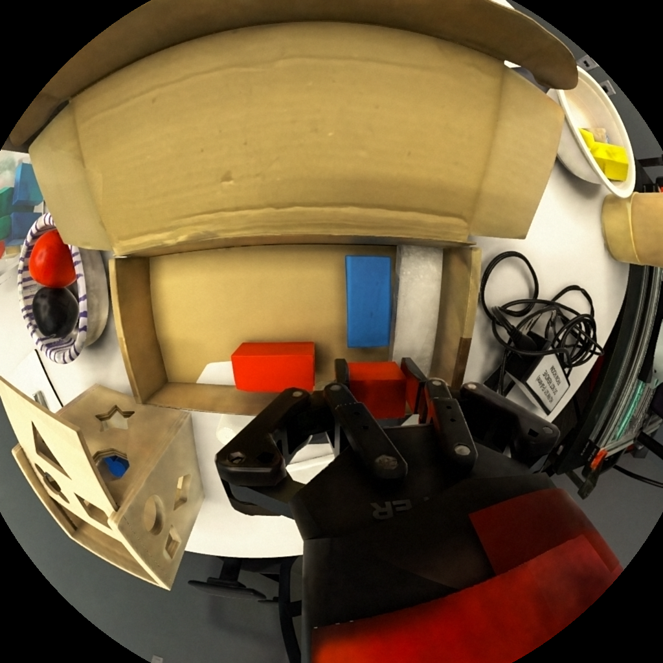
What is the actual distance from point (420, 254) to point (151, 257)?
8.57 inches

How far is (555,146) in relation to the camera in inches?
3.13

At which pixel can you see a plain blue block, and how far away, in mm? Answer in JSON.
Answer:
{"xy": [366, 320], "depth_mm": 168}

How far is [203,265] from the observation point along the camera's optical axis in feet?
0.60

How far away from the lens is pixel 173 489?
0.577 ft

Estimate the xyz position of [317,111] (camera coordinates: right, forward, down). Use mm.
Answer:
(-7, 93, -105)

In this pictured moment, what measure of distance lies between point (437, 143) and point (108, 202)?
19.8 centimetres

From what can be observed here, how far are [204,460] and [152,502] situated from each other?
10.2 cm

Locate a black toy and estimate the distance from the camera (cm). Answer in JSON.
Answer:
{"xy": [61, 316], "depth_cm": 15.2}

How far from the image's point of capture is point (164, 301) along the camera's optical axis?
18.9cm

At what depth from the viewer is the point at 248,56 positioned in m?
0.07

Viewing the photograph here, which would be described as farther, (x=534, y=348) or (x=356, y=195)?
(x=534, y=348)

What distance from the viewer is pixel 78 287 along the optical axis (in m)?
0.14

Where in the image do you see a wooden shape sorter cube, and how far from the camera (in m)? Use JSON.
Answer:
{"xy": [169, 502], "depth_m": 0.166}

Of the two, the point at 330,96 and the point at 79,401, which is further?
the point at 79,401

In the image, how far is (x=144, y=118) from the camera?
0.08m

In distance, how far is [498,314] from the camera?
0.18 meters

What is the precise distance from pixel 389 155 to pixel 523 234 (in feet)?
0.32

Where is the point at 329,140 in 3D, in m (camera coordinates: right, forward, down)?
(-0.001, 0.105, -0.094)

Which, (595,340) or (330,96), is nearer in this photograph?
(330,96)
